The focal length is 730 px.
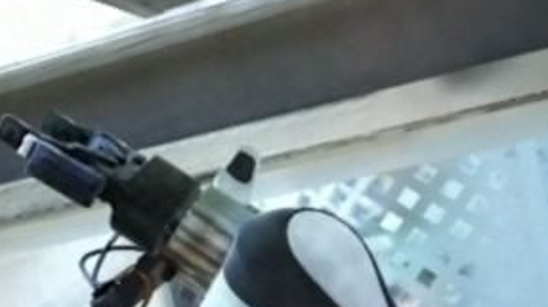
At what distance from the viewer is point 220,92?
1.30 metres

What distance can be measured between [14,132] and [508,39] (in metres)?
0.90

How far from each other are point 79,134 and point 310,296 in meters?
0.32

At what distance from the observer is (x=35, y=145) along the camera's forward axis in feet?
1.83

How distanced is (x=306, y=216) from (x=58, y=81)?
97.6 cm

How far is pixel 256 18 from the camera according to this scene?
125.9 centimetres

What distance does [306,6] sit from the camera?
4.188ft

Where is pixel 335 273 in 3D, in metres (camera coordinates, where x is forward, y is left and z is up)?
(0.448, -0.036, -0.073)

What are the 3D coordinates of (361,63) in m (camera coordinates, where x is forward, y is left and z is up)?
(1.274, -0.144, 0.149)

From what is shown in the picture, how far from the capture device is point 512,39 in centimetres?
124.6

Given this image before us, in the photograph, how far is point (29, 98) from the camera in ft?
4.41

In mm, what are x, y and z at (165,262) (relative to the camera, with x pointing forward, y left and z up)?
(582, 88, -88)

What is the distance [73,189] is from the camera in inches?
21.58

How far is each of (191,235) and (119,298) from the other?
0.08m

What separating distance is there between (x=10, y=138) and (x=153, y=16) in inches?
15.40

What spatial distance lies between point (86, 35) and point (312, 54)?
44.9 centimetres

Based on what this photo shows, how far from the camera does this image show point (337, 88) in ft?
4.21

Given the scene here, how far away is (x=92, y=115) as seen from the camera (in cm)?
133.4
